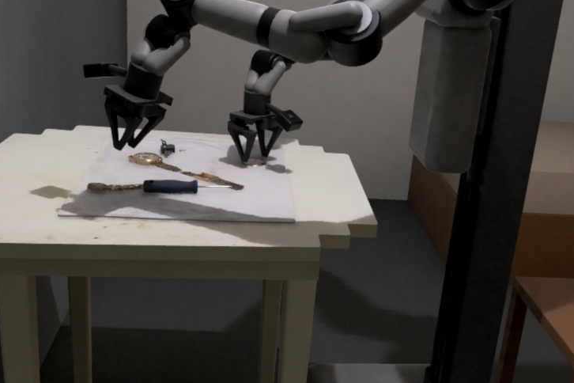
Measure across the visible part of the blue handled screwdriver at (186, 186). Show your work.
Actual size ≈ 16.4 cm
Endpoints: (143, 186), (233, 186)
Apparent size = 233 - 143 = 90 px
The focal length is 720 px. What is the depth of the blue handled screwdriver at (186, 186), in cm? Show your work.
Depth = focal length · actual size / apparent size = 720 · 16.4 / 90 = 131.2 cm
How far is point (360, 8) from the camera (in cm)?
104.3
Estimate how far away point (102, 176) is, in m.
1.38
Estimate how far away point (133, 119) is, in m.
1.14
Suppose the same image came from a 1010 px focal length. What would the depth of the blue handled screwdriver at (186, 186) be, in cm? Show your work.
Depth = focal length · actual size / apparent size = 1010 · 16.4 / 90 = 184.0 cm
